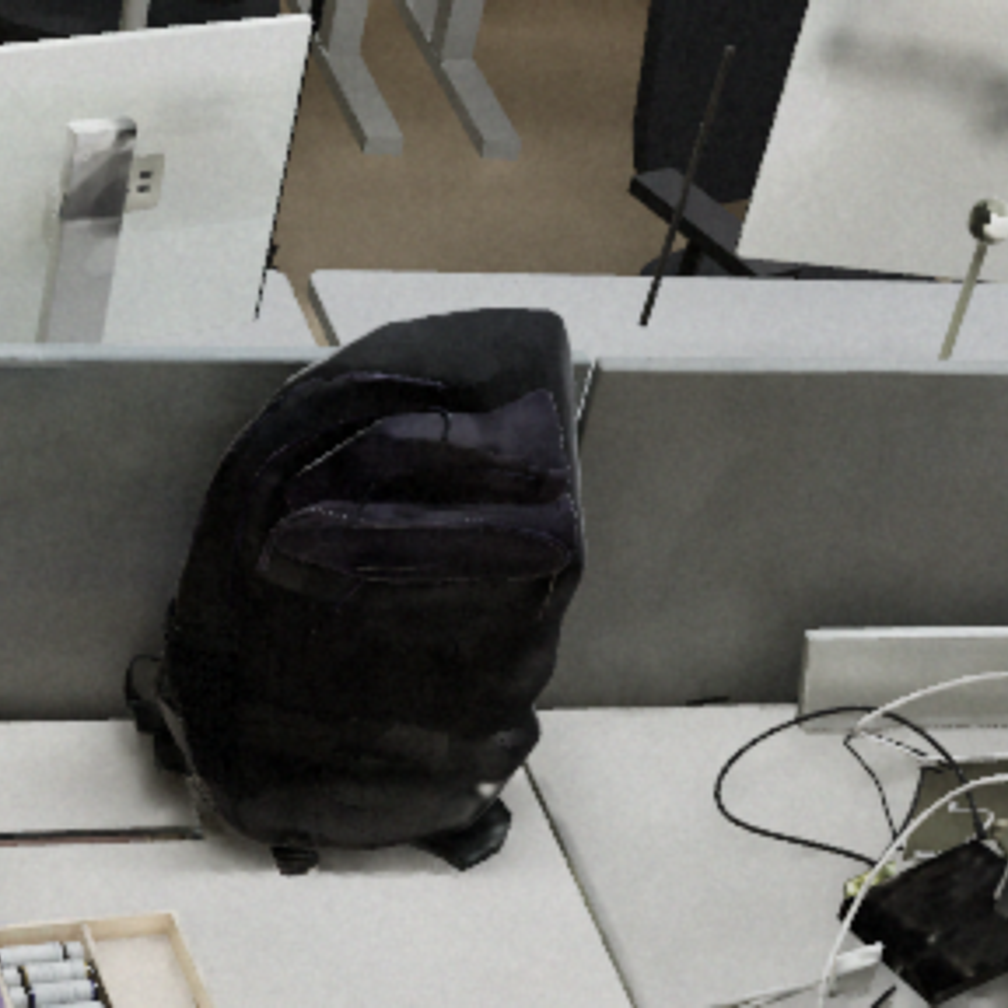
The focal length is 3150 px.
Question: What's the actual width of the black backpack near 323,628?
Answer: Approx. 36cm.

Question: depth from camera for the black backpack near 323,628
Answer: Approx. 284cm.

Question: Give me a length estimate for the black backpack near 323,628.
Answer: Approx. 54cm.

